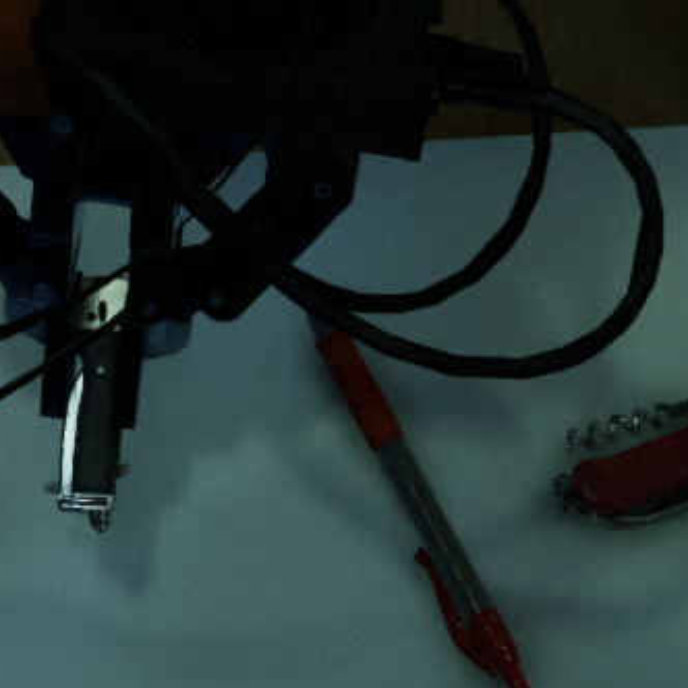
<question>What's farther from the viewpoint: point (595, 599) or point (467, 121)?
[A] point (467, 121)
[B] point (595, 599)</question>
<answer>[A]</answer>
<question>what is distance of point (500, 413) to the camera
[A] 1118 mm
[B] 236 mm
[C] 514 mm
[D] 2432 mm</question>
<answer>[A]</answer>
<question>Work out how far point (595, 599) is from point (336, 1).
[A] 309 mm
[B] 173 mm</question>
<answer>[A]</answer>
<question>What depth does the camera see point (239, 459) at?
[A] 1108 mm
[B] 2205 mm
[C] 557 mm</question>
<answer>[A]</answer>
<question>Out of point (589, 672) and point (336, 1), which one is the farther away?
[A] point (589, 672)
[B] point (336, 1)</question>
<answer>[A]</answer>
